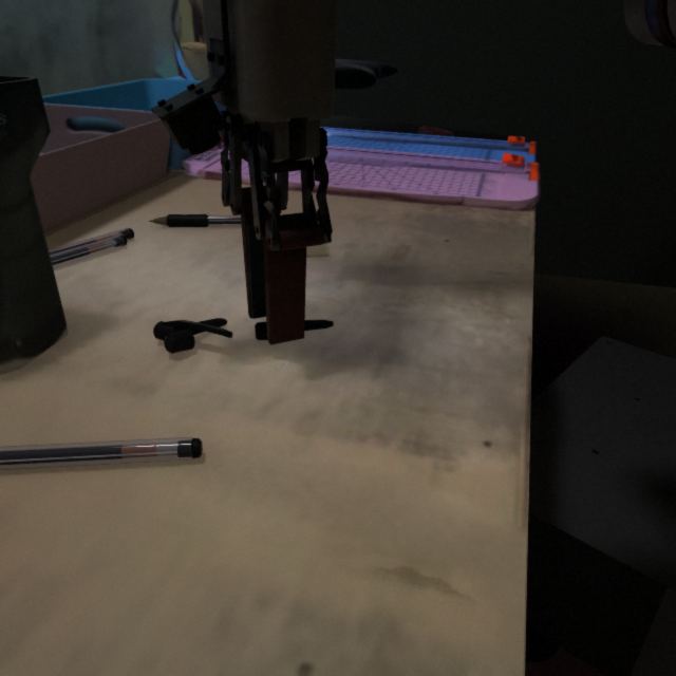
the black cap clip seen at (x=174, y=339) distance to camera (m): 0.340
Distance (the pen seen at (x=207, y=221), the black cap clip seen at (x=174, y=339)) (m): 0.228
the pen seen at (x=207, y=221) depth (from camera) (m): 0.541
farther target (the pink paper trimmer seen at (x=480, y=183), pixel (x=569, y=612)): pixel (x=569, y=612)
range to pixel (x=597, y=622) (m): 0.776
